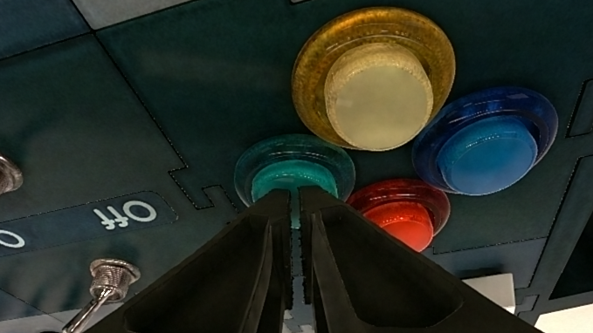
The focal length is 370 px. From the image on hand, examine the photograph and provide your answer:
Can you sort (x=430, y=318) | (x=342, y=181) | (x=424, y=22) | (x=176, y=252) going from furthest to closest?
(x=176, y=252) → (x=342, y=181) → (x=424, y=22) → (x=430, y=318)

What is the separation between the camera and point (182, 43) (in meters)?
0.073

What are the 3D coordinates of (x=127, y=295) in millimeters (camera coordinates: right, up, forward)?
(-68, -53, 146)

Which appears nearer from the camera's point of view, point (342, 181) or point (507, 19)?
point (507, 19)

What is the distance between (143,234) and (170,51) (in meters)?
0.066

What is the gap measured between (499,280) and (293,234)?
7.8 centimetres

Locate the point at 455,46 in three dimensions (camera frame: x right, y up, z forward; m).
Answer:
(0.032, 0.024, 0.074)

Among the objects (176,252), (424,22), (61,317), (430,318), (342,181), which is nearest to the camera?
(430,318)

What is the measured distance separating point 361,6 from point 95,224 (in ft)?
0.323

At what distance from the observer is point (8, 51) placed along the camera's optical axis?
0.243ft

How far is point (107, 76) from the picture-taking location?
78 mm

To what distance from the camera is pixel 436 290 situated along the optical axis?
0.045 meters

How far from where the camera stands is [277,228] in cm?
7.1

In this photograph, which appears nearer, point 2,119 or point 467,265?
point 2,119

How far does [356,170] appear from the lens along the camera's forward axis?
0.098 meters

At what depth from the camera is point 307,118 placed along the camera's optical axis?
0.267 ft

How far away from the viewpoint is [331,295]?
0.048 metres

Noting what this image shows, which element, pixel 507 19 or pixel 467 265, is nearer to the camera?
pixel 507 19

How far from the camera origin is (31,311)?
0.155 metres

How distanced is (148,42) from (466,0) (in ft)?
0.198

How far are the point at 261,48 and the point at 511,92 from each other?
0.177 feet

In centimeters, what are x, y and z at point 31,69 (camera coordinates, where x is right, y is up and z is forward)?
(-5.4, 2.0, 7.7)

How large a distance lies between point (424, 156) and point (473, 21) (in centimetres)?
3.2
